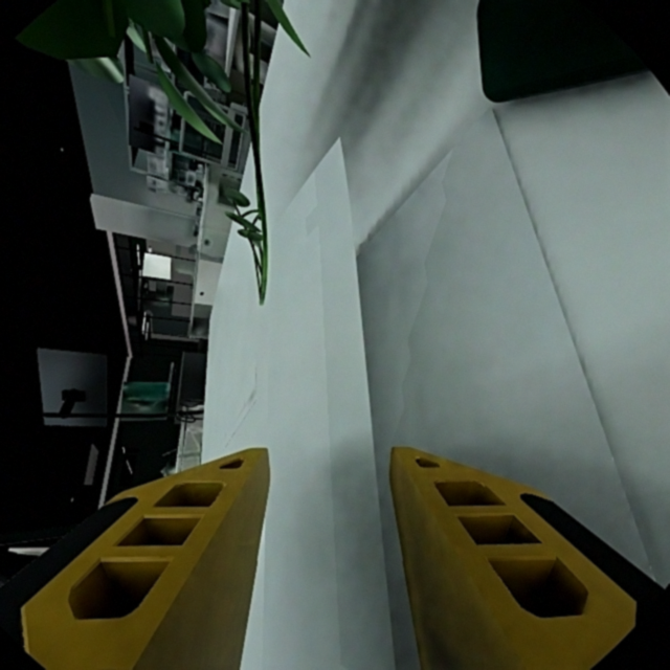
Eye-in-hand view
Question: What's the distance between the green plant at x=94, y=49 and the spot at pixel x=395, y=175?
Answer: 14.2 cm

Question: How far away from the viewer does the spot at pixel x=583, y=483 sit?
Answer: 8.7 cm

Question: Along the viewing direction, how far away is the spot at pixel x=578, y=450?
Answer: 8.9 cm

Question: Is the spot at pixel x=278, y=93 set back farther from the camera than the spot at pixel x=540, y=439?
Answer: yes

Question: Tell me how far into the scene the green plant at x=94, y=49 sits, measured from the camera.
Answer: 11.8 cm

